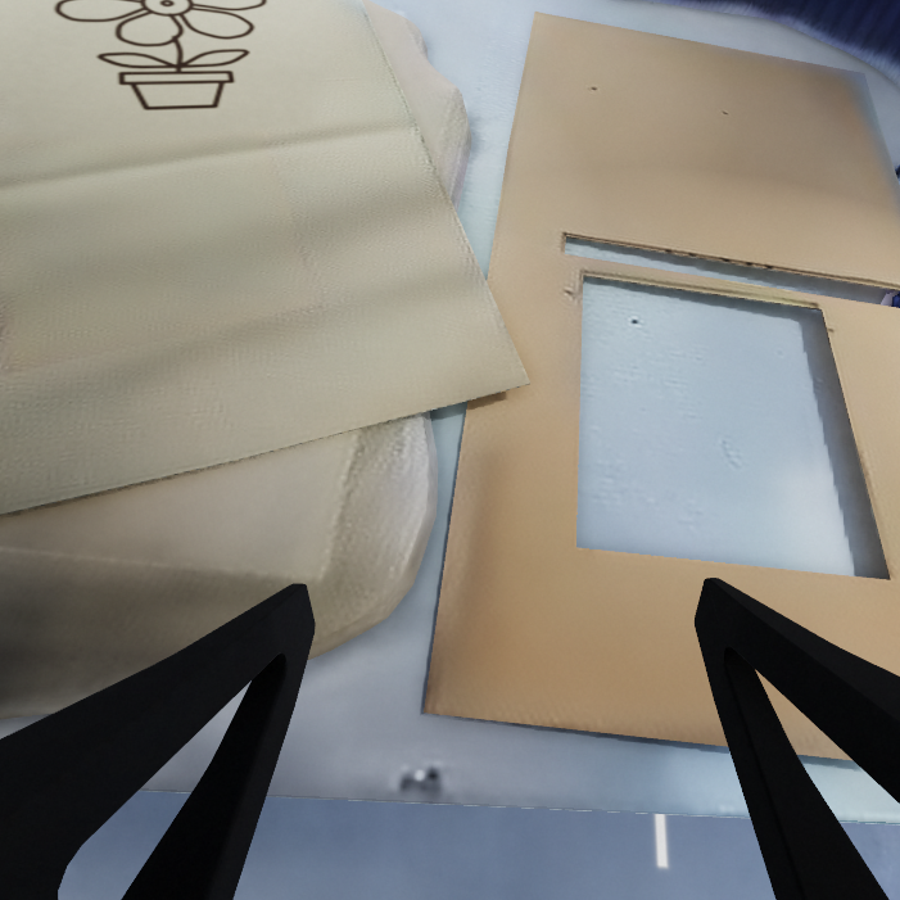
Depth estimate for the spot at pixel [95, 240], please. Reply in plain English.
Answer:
I'd say 26.5 cm.
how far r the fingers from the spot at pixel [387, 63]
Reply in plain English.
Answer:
44.1 cm from the fingertips.
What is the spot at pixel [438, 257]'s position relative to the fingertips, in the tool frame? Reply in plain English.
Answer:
4.1 cm to the left, 5.4 cm up and 24.1 cm forward to get there.
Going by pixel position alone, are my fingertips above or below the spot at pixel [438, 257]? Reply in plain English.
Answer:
The fingertips appear below the spot at pixel [438, 257] in the photo.
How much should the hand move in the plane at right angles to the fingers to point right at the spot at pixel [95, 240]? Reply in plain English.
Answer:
Just 22.3 cm to the left and 6.5 cm up.
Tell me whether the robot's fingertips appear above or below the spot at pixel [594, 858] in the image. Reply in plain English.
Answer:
The robot's fingertips appear above the spot at pixel [594, 858] in the image.
